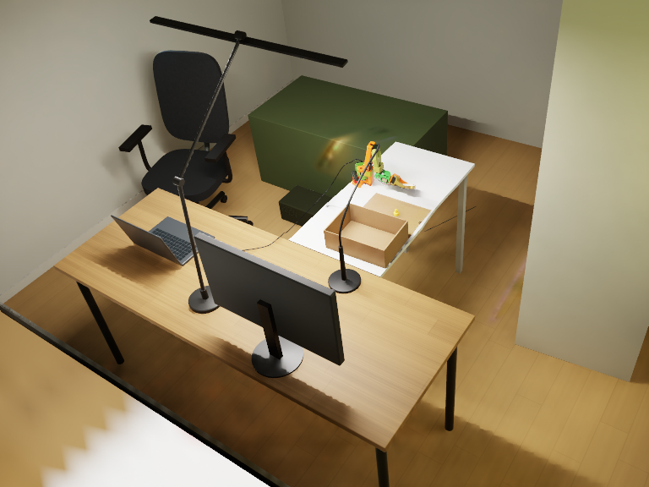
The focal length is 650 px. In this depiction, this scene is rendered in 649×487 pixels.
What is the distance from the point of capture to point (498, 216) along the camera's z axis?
4069 mm

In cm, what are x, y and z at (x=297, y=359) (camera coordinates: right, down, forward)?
(-10.3, 43.7, 243.7)

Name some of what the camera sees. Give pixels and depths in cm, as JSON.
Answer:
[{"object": "empty brown cardboard box", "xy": [381, 228], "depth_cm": 294.5}]

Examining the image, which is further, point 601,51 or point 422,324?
point 422,324

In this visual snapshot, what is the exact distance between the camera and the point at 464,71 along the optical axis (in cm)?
456.4

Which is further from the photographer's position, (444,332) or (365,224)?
(365,224)

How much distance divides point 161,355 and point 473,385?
1.65m

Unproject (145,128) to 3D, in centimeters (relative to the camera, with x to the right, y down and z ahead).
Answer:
(-109.4, -70.1, 396.1)

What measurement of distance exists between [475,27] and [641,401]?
257.9 cm

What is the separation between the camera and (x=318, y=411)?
2.27 metres

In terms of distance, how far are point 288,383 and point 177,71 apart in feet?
7.29

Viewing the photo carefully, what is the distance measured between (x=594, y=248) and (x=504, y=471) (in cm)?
103.3

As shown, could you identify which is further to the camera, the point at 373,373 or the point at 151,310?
the point at 151,310

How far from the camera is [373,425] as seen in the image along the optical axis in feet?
7.22

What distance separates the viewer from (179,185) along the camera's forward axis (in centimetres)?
232.3

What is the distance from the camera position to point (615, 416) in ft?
9.69

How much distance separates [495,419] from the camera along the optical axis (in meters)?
3.00

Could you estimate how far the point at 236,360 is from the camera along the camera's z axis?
2476 mm
